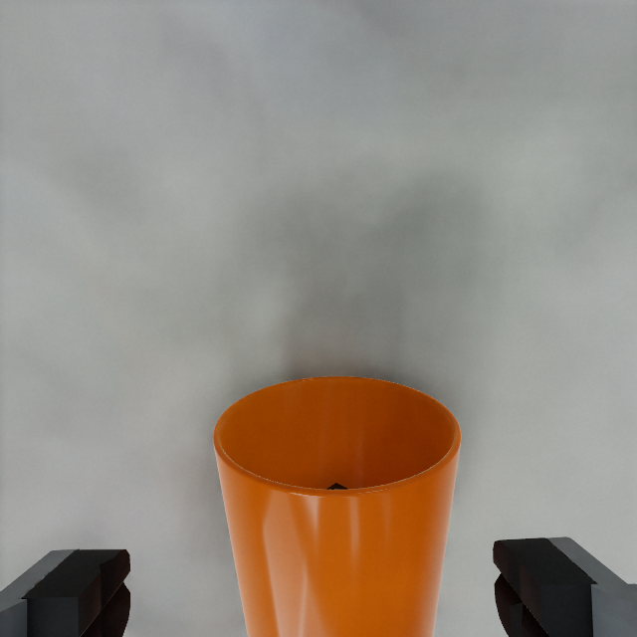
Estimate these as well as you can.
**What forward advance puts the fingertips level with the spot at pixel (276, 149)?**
1.6 inches.

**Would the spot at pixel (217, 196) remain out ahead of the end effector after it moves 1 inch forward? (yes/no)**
Yes.

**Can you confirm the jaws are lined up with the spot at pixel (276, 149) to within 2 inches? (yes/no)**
No.

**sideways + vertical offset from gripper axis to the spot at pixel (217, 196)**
Left 1.3 inches, up 3.8 inches.

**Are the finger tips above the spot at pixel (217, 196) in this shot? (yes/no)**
No.

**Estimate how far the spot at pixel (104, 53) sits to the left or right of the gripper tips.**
Left 2.7 inches.

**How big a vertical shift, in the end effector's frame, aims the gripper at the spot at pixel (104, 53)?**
Up 5.6 inches.

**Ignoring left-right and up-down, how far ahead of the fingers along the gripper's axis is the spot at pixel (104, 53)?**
1.4 inches.

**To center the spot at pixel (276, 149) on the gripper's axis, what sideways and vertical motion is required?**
Left 0.5 inches, up 4.4 inches.

